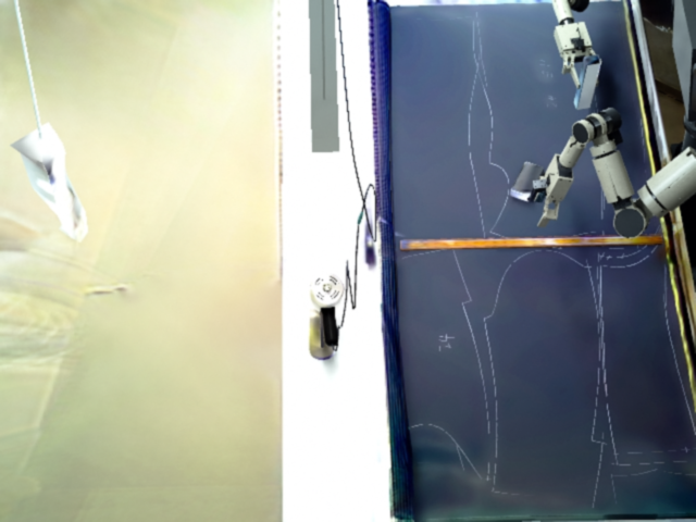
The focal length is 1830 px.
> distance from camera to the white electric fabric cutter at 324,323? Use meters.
4.42 metres
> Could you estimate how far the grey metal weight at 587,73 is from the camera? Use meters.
4.83 metres
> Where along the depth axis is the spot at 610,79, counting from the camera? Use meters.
5.15 metres
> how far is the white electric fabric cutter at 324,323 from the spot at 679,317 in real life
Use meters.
0.90 metres
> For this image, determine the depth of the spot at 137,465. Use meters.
4.34 metres
